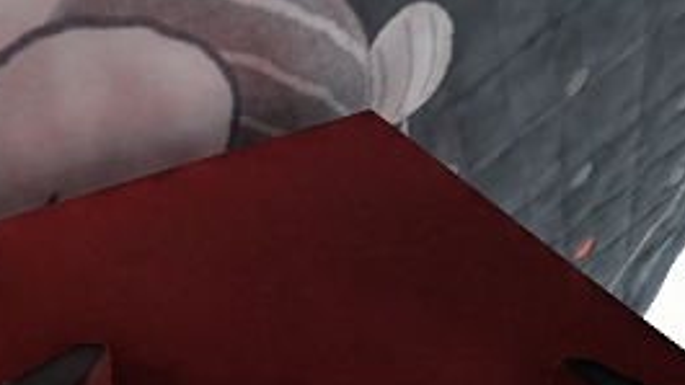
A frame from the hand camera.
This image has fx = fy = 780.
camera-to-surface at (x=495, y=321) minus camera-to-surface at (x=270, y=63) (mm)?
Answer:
-39 mm.
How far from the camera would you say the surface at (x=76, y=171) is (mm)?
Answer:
153 mm.
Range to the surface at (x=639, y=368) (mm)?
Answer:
123 mm.
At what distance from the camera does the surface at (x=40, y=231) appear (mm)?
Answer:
135 mm.
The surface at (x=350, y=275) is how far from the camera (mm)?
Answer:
134 mm.
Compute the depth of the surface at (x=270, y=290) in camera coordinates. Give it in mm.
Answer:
129 mm.
